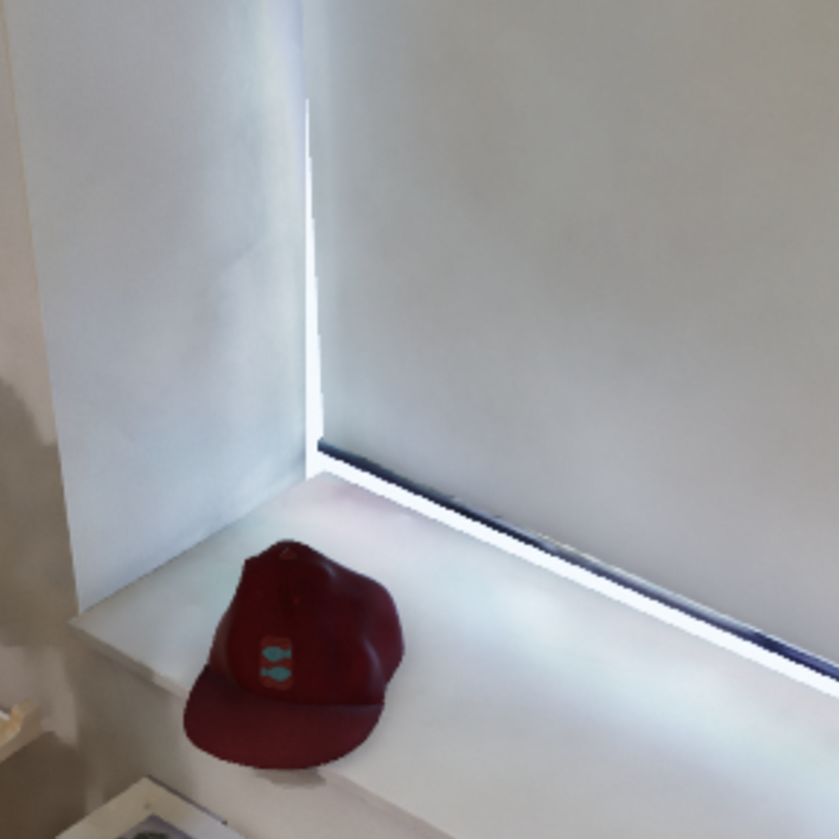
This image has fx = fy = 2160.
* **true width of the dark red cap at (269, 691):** 0.18 m.
